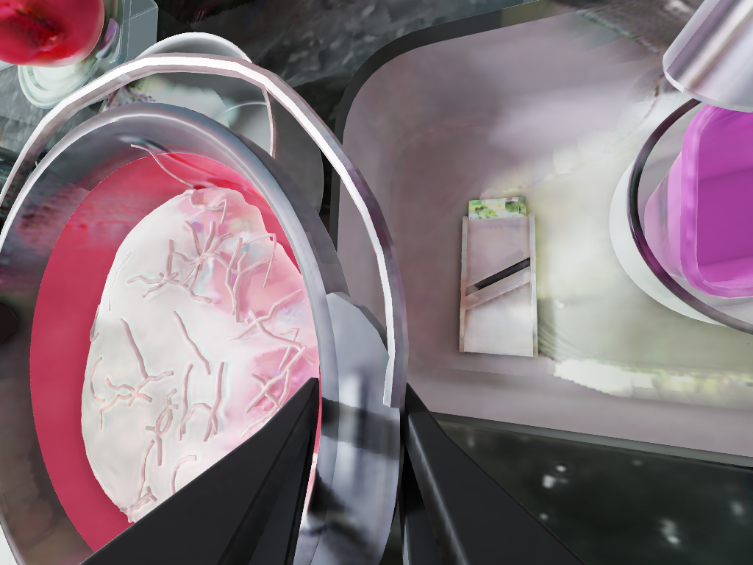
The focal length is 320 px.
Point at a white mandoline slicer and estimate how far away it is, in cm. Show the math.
Location: (497, 276)
Endpoints: (498, 198), (498, 354)
Size in pixels = 354 - 198 = 156 px
True size ≈ 19.4 cm
Depth = focal length · true size / size in pixels = 320 · 19.4 / 156 = 39.8 cm
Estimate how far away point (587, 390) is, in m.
0.354
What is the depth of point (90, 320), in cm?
19.8
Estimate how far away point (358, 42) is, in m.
0.319
